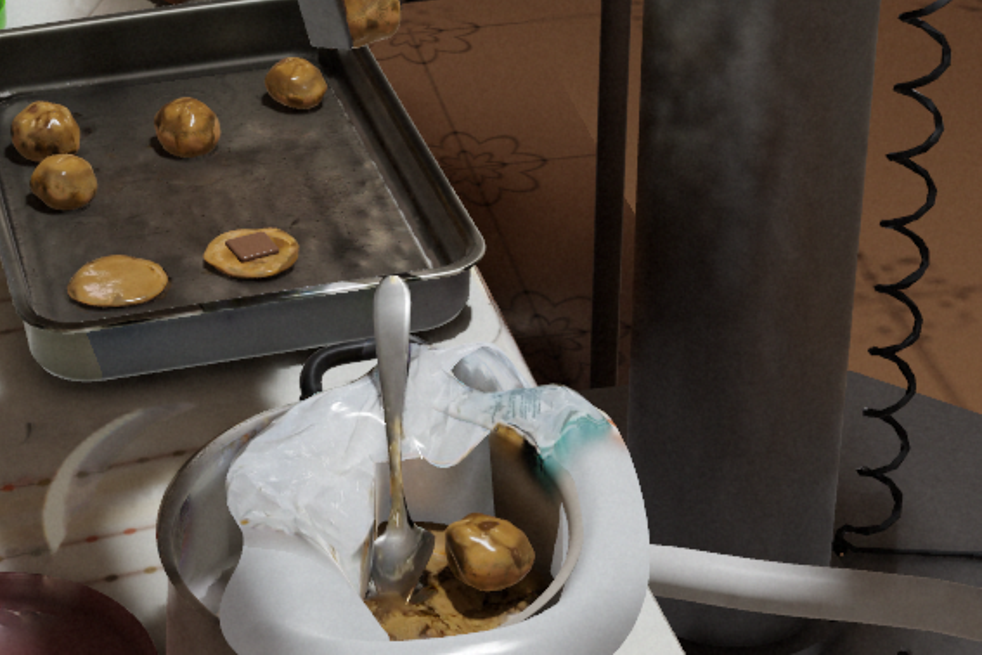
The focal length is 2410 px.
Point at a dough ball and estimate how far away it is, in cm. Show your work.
Position in the image: (54, 137)
Endpoints: (12, 137), (77, 123)
Size in the image = √((77 - 12)² + (137 - 123)²) = 66 px
True size ≈ 4.7 cm
Distance from the camera = focal length × true size / size in the image = 2410 × 4.7 / 66 = 171.6 cm
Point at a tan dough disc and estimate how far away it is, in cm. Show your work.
Position in the image: (264, 257)
Endpoints: (204, 253), (297, 253)
Size in the image = 297 - 204 = 93 px
True size ≈ 6.1 cm
Distance from the camera = focal length × true size / size in the image = 2410 × 6.1 / 93 = 158.1 cm
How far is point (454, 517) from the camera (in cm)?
128.2
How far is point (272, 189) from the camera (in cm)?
166.7
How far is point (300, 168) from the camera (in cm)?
169.2
